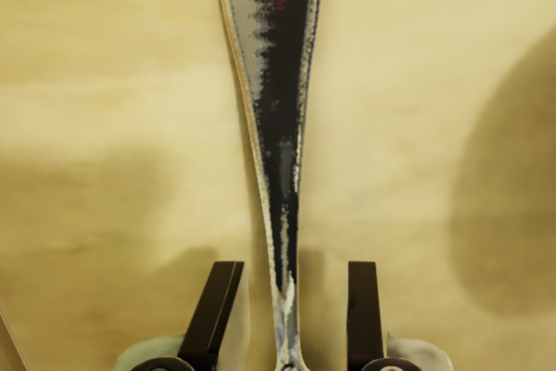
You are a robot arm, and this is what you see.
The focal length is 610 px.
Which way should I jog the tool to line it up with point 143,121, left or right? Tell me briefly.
Measured against the claw, point 143,121 lies left.

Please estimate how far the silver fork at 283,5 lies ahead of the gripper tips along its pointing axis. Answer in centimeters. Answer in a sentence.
Along the gripper's pointing direction, the silver fork at 283,5 lies ahead of the fingertips by 1.1 cm.

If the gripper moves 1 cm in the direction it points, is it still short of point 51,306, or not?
yes

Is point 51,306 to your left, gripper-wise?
yes

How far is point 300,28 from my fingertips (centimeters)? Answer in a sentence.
The gap from the gripper tips to point 300,28 is around 6.0 cm.

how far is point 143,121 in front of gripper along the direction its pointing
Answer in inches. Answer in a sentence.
The approach-axis offset between the TCP and point 143,121 is 0.7 in.

